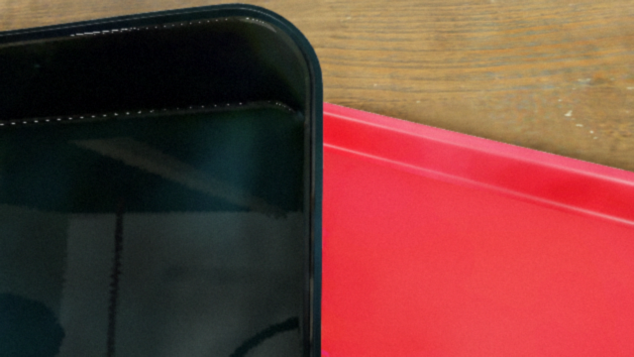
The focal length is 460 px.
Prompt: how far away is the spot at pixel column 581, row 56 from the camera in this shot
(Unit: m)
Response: 0.215 m.

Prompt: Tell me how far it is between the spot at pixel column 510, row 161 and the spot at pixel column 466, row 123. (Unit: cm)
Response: 3.4 cm.

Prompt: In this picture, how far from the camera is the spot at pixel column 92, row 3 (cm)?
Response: 28.2 cm.

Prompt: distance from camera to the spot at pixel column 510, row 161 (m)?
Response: 0.186 m.

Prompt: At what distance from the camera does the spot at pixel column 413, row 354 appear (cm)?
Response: 18.1 cm.

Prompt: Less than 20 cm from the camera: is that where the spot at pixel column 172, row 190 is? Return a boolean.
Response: True

